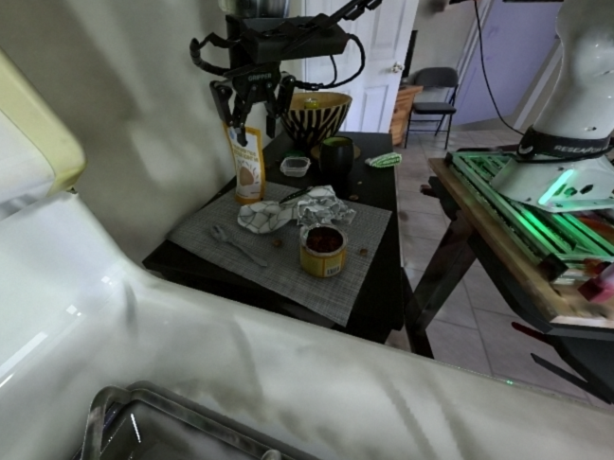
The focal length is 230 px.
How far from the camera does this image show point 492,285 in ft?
4.310

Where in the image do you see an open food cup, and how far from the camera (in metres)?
(332,268), 0.402 metres

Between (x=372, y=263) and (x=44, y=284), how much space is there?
1.424 ft

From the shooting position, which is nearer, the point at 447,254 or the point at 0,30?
the point at 0,30

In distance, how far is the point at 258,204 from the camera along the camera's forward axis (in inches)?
21.04

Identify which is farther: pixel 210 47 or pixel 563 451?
pixel 210 47

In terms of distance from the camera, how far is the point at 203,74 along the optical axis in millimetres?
533

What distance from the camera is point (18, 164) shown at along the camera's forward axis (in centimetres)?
9.8

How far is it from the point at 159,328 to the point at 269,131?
370 millimetres

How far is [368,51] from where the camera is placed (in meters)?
1.405

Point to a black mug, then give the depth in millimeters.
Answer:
[337, 168], 651 millimeters

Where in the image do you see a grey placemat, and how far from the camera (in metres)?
(197, 231), 0.514 metres

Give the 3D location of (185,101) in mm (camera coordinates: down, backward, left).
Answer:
(-293, -494, 282)

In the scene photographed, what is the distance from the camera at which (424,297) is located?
86.5 centimetres

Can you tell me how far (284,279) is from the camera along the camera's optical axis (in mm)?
414

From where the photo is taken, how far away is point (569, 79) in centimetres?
45.2

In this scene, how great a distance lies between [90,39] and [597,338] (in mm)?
968

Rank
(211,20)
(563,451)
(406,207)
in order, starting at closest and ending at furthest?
(563,451) < (211,20) < (406,207)

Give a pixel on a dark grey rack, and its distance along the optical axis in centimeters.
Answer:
(93, 435), 10.0 centimeters

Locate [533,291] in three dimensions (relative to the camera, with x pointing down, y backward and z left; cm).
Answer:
(10.8, -42.9, -39.2)

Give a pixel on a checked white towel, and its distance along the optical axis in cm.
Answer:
(321, 202), 53.3 cm

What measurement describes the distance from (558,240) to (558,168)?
0.156 meters
